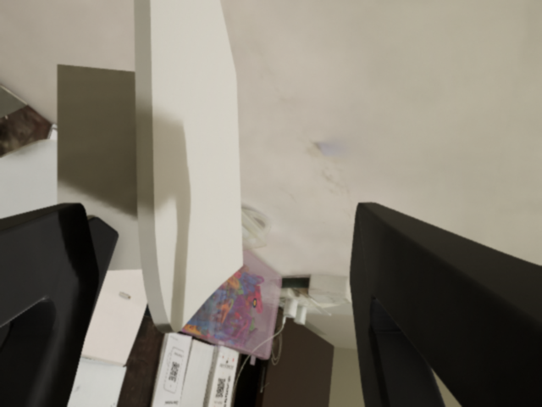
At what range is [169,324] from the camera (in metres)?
0.064

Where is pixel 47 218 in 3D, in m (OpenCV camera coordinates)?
(-0.027, 0.002, 0.059)

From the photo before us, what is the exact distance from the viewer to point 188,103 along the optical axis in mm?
91

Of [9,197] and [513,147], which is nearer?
[9,197]

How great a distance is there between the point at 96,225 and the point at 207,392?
31.20 inches

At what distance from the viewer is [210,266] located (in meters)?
0.120

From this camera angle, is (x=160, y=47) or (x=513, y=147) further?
(x=513, y=147)

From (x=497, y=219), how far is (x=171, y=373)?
572mm

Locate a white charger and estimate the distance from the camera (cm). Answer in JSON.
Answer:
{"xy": [289, 313], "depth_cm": 118.8}

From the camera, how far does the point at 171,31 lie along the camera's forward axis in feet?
0.244

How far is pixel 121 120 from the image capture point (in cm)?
24.4

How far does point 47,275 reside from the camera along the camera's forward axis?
5.9cm

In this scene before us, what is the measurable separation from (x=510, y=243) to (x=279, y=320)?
0.721 meters

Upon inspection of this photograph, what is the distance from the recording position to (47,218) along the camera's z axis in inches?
2.31

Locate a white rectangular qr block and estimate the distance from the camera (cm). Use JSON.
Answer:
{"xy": [168, 379], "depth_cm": 81.8}

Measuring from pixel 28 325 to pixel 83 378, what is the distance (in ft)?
2.072

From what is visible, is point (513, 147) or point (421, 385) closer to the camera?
point (421, 385)

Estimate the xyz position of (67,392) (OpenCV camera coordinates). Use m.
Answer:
(-0.027, 0.025, 0.065)

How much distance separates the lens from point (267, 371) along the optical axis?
4.103 feet
